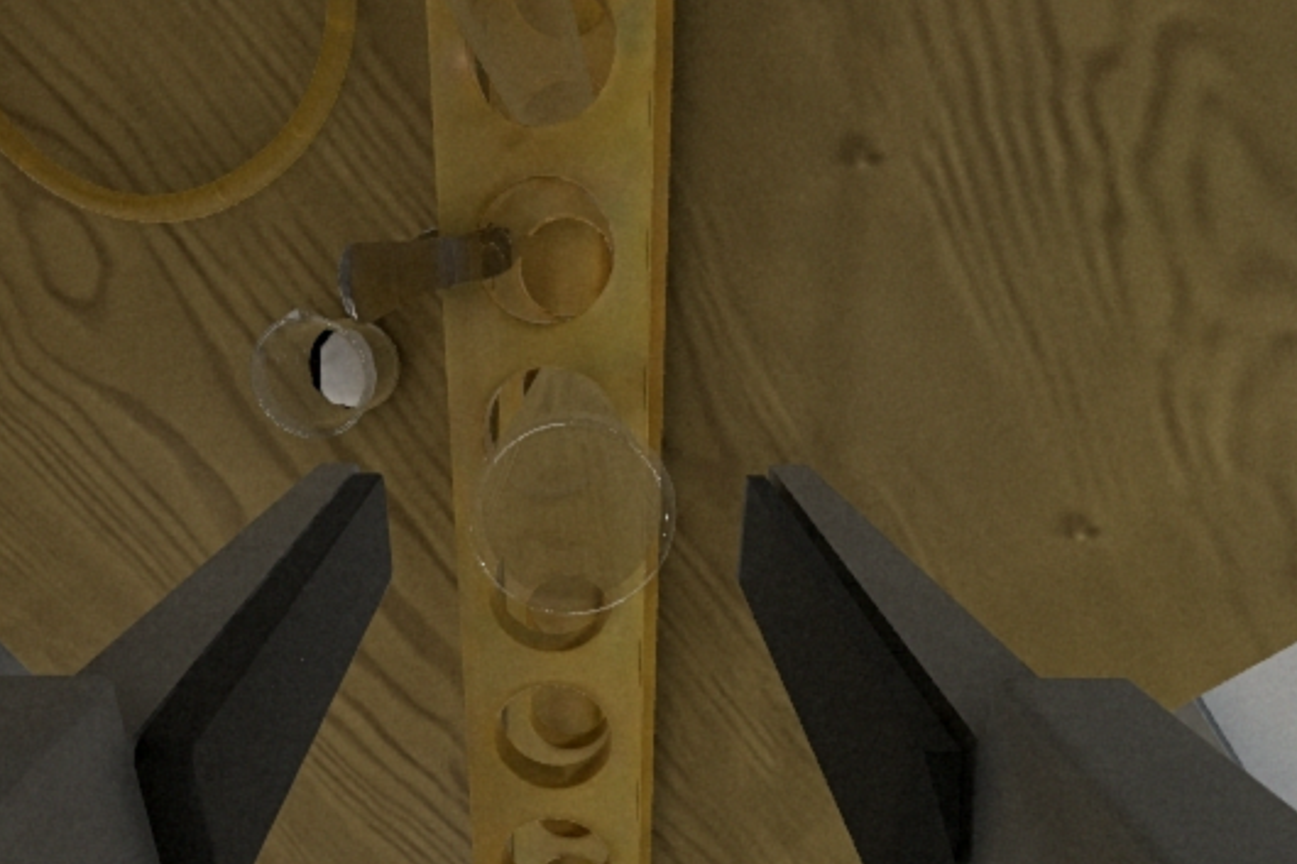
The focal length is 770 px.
Camera-to-yellow rubber tube seen at (x=135, y=209) range?
A) 0.268 m
B) 1.059 m
C) 0.533 m
D) 2.106 m
A

The glass test tube seen at (x=583, y=468): how wide?
A) 0.203 m
B) 0.021 m
C) 0.044 m
D) 0.095 m
B

Camera distance of the glass test tube seen at (x=583, y=468)?
A) 0.150 m
B) 0.288 m
A

